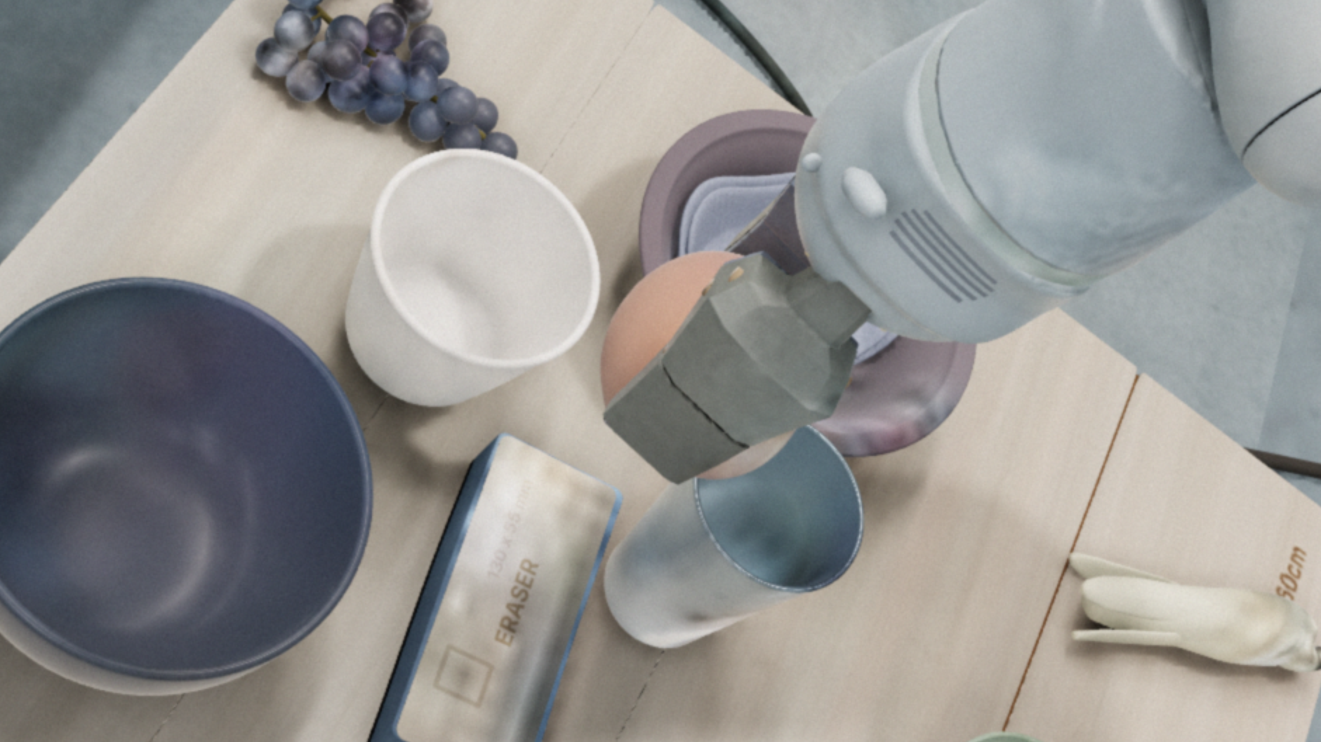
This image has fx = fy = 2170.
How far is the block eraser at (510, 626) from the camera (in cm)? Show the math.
True size ~ 6.0 cm
Edges: (419, 594), (571, 648)
Size in the image = sqrt((571 - 419)**2 + (648 - 594)**2) = 161 px
Distance = focal length * true size / size in the image = 2170 * 6.0 / 161 = 80.9 cm
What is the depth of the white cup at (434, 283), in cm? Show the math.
True size ~ 10.0 cm
Edges: (345, 327), (578, 214)
Size in the image = sqrt((578 - 345)**2 + (327 - 214)**2) = 259 px
Distance = focal length * true size / size in the image = 2170 * 10.0 / 259 = 83.8 cm
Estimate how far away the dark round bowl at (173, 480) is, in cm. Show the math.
True size ~ 14.6 cm
Edges: (157, 278), (157, 695)
Size in the image = 695 - 278 = 417 px
Distance = focal length * true size / size in the image = 2170 * 14.6 / 417 = 76.0 cm
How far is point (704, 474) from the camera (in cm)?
71.5
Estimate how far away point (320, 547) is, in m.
0.77
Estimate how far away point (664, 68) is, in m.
1.00
